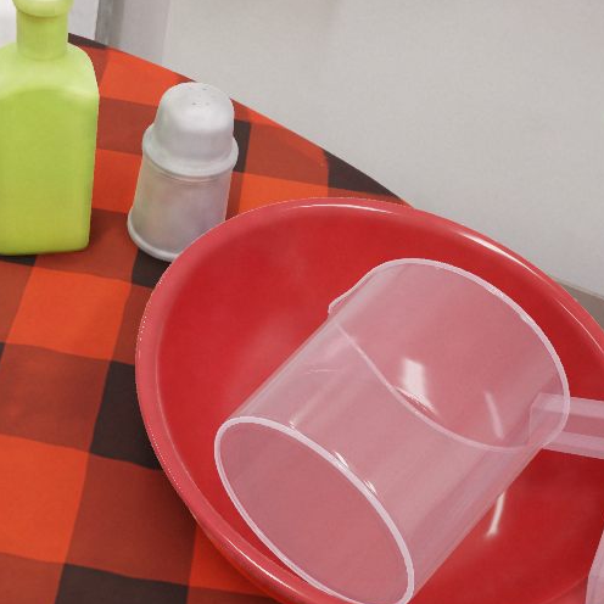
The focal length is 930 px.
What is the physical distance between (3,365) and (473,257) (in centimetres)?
17.9

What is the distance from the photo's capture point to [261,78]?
1.33 meters

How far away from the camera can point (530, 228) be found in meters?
1.37

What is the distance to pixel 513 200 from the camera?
1.35 m

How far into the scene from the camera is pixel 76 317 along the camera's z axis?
357 millimetres

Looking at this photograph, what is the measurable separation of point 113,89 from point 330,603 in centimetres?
29.7

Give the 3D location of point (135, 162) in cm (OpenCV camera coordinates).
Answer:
(-7.8, -6.5, 42.3)

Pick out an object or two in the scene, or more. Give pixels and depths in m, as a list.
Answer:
- green bottle [28,139]: 0.326 m
- grey shaker [199,136]: 0.344 m

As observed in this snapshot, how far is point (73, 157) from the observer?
0.34 metres

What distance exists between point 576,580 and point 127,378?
16.3 cm

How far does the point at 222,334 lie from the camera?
342 mm

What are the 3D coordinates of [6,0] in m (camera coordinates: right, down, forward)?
(-0.123, -0.126, 0.366)

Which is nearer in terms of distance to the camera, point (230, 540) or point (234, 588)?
point (230, 540)

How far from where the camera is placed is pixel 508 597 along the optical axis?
301 millimetres

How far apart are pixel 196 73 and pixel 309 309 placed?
107.1 centimetres

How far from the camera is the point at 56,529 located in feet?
0.99
